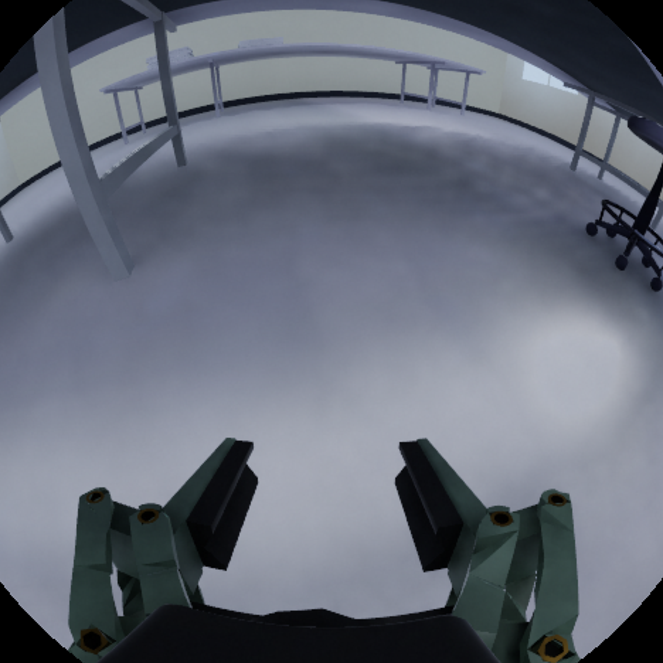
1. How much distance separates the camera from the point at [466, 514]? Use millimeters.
60 millimeters
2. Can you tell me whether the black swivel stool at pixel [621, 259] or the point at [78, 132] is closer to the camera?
The point at [78, 132]
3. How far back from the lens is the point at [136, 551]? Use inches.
1.5 inches
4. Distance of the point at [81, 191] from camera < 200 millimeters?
No
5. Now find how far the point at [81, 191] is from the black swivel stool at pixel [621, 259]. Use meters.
1.224 meters
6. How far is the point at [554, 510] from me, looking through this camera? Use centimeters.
4.8 centimeters
